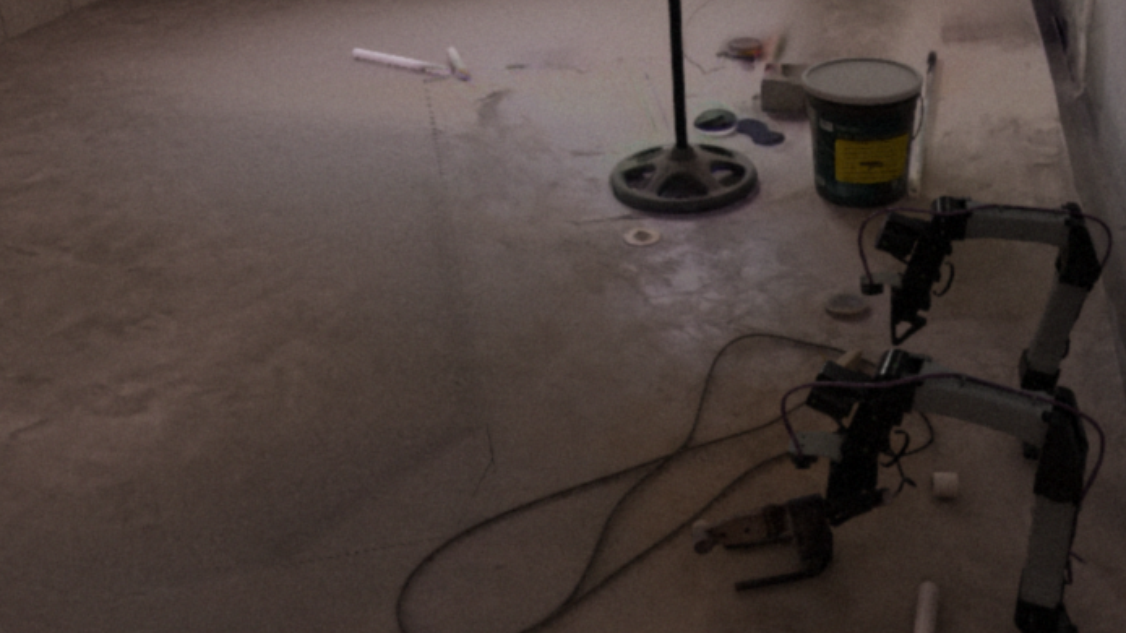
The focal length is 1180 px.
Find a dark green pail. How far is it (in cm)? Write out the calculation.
Position in the image: (873, 155)
Edges: (862, 56), (862, 208)
Apparent size = 208 - 56 = 152 px
Real size ≈ 44.1 cm
Depth = focal length * real size / apparent size = 1180 * 44.1 / 152 = 342.4 cm
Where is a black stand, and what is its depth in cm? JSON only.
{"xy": [714, 164], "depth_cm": 334.7}
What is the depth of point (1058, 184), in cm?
332.4
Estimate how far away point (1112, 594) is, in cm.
192.7
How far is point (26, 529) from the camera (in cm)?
213.5
